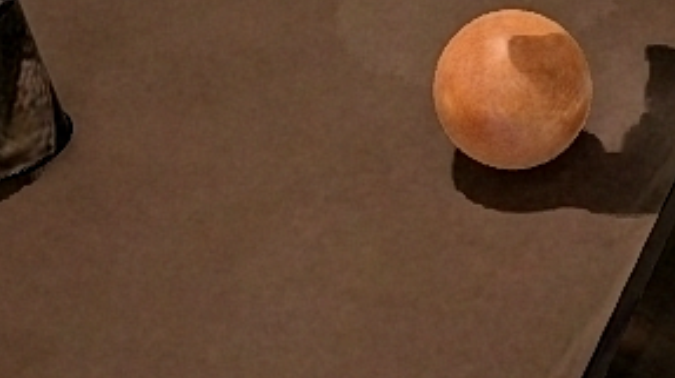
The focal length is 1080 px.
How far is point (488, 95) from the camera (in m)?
0.549
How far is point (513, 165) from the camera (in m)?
0.580
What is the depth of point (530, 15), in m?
0.568
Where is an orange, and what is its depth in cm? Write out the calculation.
Location: (523, 106)
Edge pixels: (477, 19), (547, 159)
Apparent size = √((547 − 477)² + (159 − 19)²) = 157 px
True size ≈ 8.2 cm
Distance from the camera = focal length × true size / apparent size = 1080 × 8.2 / 157 = 56.4 cm
